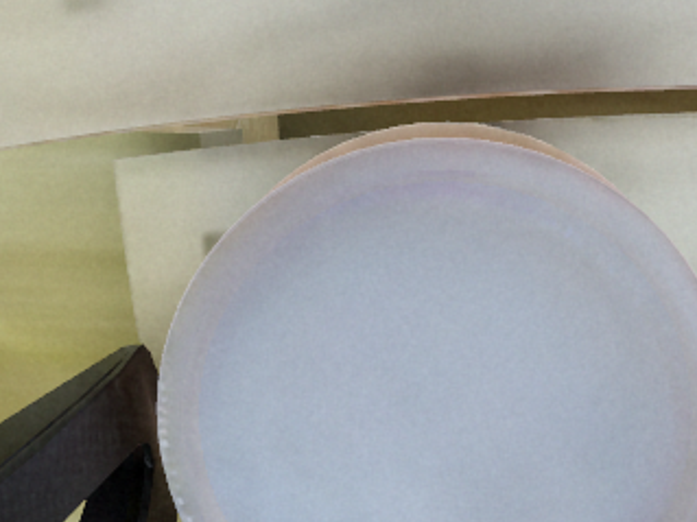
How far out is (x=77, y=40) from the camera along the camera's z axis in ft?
0.364

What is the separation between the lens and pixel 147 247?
177 mm

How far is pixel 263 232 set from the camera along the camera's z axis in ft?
0.254

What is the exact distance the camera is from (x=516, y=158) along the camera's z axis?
0.242 feet

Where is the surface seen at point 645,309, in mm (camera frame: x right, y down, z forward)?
(29, 5, 77)

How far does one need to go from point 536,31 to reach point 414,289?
4.5 centimetres

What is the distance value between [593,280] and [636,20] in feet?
0.146

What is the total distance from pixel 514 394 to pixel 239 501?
0.032 m

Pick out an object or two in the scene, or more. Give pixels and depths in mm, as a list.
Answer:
- orange jar (365, 365): 81 mm

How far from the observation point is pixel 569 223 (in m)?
0.077

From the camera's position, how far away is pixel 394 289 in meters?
0.080

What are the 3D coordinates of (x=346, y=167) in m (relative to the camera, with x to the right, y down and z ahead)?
(0.000, -0.009, 0.076)

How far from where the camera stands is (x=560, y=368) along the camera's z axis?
0.258ft

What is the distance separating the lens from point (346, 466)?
3.26 inches
